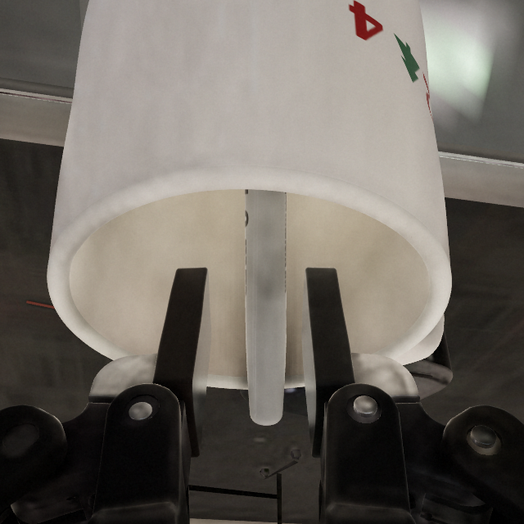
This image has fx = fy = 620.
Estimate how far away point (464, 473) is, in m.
0.095
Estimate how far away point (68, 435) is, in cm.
10.4
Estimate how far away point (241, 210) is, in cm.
20.9
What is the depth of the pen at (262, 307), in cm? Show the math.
Actual size ≈ 1.1 cm
Opposite edges: (245, 307), (286, 307)
Apparent size = 286 − 245 = 41 px
Depth = focal length × actual size ÷ apparent size = 620 × 1.1 ÷ 41 = 16.6 cm
